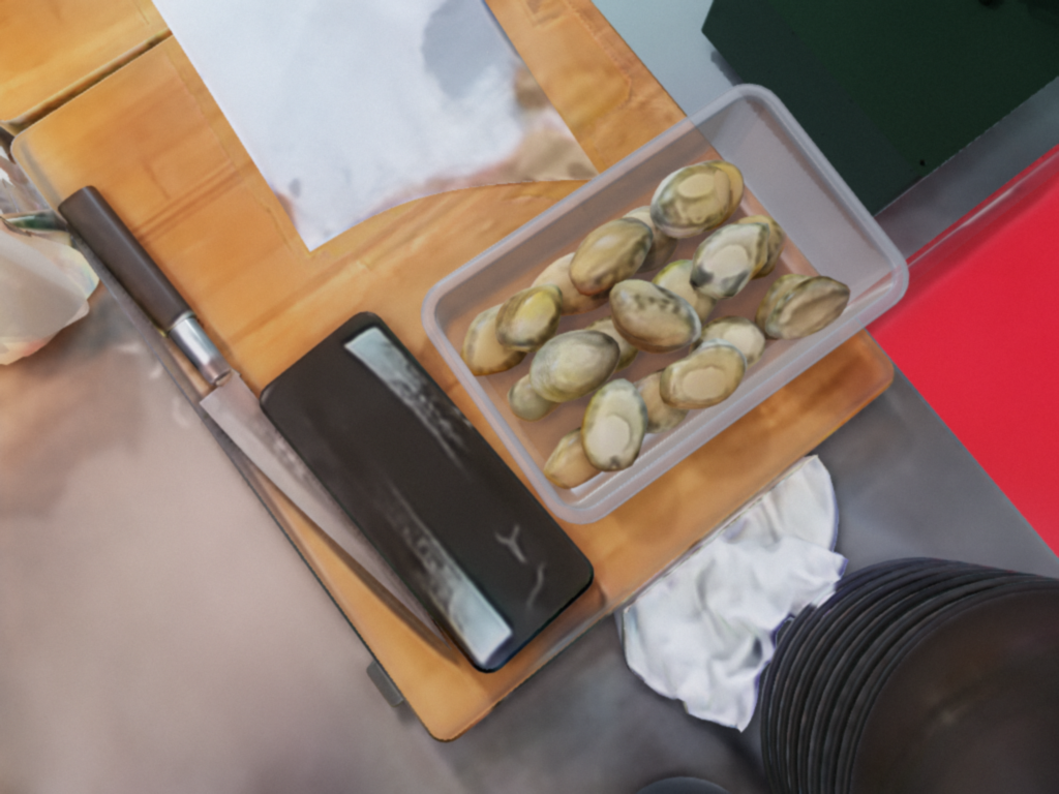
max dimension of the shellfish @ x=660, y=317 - 2.3 in
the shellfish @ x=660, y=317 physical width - 1.6 in
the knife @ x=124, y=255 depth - 17.7 in
